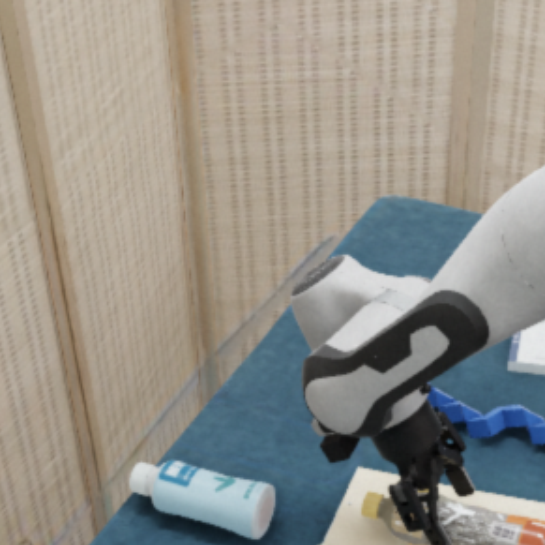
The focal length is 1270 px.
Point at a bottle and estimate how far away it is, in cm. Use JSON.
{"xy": [171, 480], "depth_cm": 148.3}
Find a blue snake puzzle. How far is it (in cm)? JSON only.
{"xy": [536, 431], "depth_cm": 158.8}
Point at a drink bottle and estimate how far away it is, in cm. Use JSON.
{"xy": [467, 529], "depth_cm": 141.6}
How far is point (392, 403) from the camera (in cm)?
115.6
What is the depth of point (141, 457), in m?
2.379
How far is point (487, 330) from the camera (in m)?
1.048
